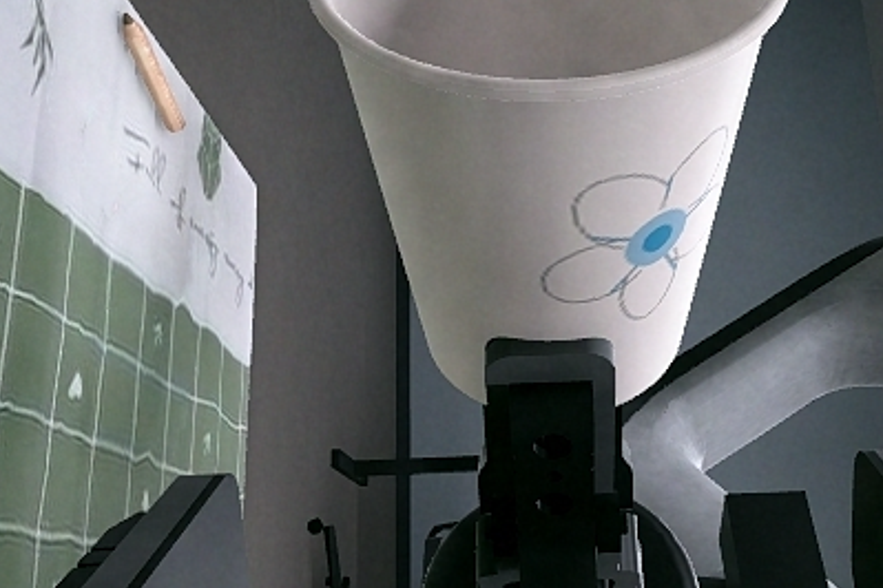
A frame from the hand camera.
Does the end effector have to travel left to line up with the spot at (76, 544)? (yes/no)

yes

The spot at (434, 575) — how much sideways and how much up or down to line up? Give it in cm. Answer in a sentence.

Move 3.0 centimetres to the left and 7.3 centimetres down to align with the spot at (434, 575).

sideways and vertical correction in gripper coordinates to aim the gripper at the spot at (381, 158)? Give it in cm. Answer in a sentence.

Aligning the claw with the spot at (381, 158) in the gripper's own frame takes 2.6 centimetres to the left and 4.9 centimetres up.

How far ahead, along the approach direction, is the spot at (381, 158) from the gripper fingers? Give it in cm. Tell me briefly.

Around 2.1 centimetres to go.

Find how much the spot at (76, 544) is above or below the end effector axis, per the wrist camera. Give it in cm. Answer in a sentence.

Move 16.8 centimetres down.

